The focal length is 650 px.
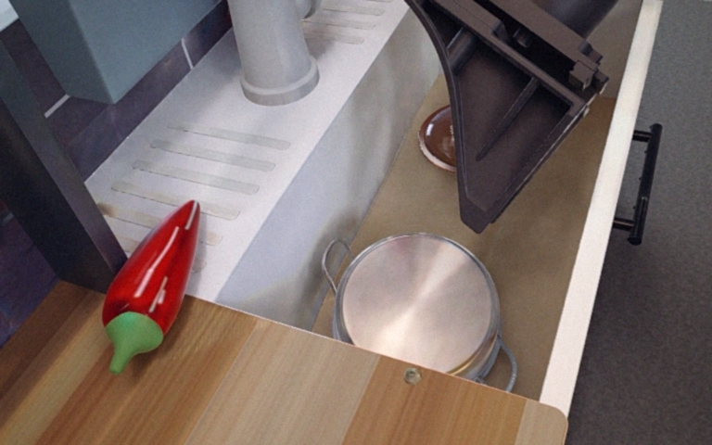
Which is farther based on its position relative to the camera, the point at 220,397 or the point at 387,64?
the point at 387,64

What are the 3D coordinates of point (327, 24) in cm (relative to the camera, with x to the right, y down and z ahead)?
(-2.0, -13.8, 45.0)

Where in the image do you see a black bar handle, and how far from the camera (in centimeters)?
(646,172), 76.4 centimeters

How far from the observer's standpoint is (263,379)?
26.7 cm

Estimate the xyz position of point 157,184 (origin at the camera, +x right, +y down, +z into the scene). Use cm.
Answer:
(-11.0, -2.1, 35.9)

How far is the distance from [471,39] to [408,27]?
0.173 meters

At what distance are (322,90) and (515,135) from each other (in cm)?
13.9

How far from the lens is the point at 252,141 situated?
1.222ft

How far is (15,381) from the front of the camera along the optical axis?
282 millimetres

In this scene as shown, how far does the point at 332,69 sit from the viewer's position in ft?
1.355

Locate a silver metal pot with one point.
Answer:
[406,302]

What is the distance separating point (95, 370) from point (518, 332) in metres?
0.231

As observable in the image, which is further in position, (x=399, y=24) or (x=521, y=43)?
(x=399, y=24)

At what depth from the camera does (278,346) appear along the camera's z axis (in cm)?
27.7

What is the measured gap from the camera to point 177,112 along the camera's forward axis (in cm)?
40.2

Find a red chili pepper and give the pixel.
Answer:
(150, 267)

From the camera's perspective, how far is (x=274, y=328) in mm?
284

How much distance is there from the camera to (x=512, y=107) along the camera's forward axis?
11.73 inches

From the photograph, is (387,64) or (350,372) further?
(387,64)

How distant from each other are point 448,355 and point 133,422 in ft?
0.516
